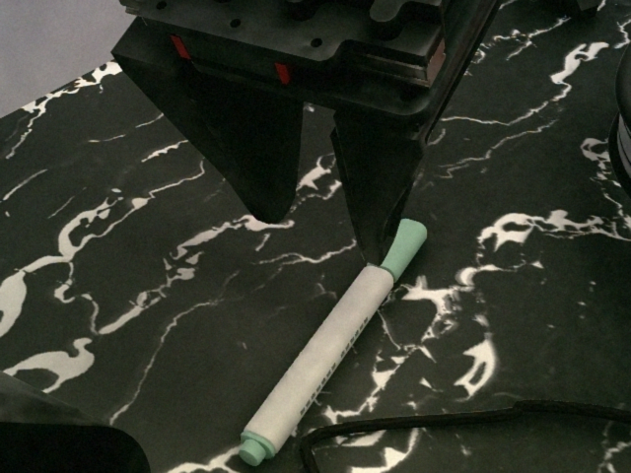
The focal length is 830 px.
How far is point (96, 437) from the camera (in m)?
0.119
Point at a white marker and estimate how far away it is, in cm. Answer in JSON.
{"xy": [338, 327], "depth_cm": 29.2}
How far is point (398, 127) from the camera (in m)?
0.174
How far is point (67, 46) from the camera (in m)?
0.487
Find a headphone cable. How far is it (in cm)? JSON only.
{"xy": [465, 419], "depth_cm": 26.9}
